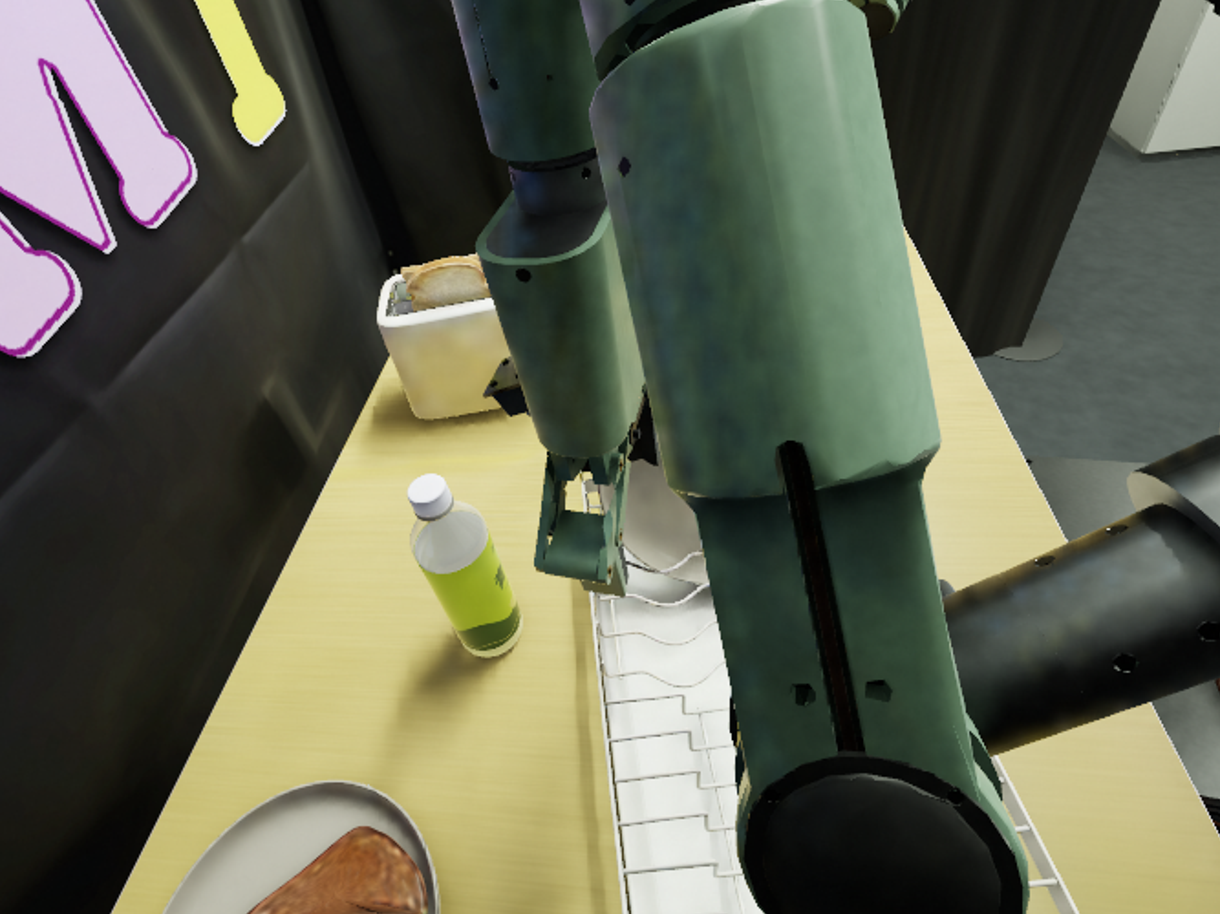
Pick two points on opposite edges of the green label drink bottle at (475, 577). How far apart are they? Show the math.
True size ≈ 6.1 cm
Endpoints: (437, 597), (502, 564)
Size in the image = sqrt((502 - 437)^2 + (597 - 564)^2) = 73 px
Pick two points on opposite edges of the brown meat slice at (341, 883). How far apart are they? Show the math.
True size ≈ 11.8 cm
Endpoints: (260, 902), (418, 866)
Size in the image = sqrt((418 - 260)^2 + (902 - 866)^2) = 162 px
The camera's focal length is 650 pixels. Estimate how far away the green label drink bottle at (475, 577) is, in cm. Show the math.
Distance from the camera = focal length * true size / size in the image = 650 * 6.1 / 73 = 54.3 cm
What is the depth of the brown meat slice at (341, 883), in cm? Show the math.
Distance from the camera = focal length * true size / size in the image = 650 * 11.8 / 162 = 47.3 cm
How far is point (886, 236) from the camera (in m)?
0.130
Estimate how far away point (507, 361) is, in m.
0.319
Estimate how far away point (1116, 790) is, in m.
0.465
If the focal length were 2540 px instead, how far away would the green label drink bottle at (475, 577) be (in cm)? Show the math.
Distance from the camera = focal length * true size / size in the image = 2540 * 6.1 / 73 = 212.2 cm
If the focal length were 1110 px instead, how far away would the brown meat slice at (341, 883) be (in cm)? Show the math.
Distance from the camera = focal length * true size / size in the image = 1110 * 11.8 / 162 = 80.9 cm
